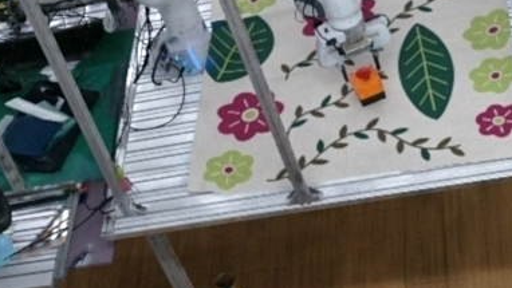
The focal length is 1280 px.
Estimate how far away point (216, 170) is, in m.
3.446
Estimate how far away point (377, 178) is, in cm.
328.5
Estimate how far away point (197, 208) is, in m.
3.385
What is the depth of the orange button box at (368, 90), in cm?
350.3
